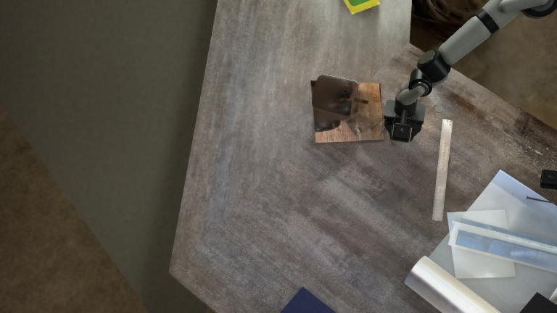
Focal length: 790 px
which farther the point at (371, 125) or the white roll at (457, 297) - the point at (371, 125)
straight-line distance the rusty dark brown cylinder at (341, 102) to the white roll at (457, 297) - 0.6 m
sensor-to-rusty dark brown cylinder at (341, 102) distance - 2.1 m
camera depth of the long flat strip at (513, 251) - 1.9 m
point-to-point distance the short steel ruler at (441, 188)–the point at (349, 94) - 0.3 m
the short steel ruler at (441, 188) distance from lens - 2.0 m
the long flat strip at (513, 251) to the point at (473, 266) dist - 0.1 m
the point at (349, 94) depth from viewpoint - 2.1 m
